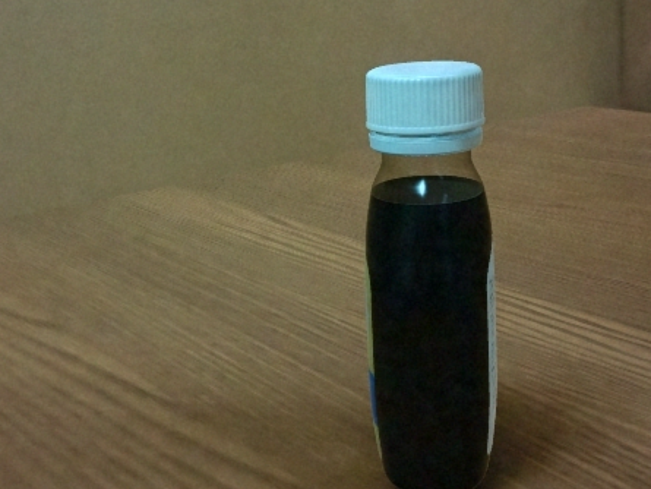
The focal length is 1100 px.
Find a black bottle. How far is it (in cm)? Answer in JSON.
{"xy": [422, 251], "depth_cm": 27.6}
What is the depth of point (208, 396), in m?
0.366
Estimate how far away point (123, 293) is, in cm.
48.2
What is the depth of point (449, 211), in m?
0.277
